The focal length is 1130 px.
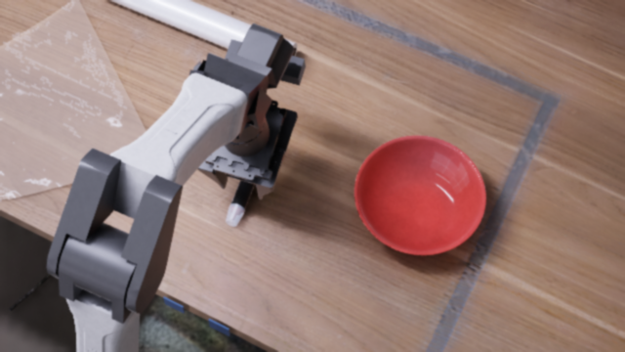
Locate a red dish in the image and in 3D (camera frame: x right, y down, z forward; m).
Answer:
(392, 190), at (0.102, 0.018, 1.450)

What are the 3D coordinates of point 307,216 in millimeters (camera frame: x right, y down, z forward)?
(-7, 51, 1439)

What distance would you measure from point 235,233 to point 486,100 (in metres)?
0.384

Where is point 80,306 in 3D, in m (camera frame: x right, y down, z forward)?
(-0.213, 0.120, 1.040)

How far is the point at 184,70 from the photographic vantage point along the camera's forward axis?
1529mm

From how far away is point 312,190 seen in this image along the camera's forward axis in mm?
1455

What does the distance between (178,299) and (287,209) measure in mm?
180

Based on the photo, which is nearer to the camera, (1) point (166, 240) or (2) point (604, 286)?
(1) point (166, 240)

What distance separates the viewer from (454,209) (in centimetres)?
143.7

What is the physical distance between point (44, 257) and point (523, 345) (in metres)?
1.247

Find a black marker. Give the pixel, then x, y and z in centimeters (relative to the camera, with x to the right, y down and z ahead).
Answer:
[248,188], at (-8.1, 1.5, 143.3)

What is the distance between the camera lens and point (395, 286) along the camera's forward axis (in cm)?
140.0

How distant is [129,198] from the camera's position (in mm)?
1019

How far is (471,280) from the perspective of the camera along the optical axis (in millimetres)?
1406

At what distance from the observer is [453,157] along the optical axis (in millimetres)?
1434

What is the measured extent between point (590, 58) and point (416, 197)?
0.328 m

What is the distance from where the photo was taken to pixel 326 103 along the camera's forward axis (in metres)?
1.512

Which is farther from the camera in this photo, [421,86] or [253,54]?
[421,86]
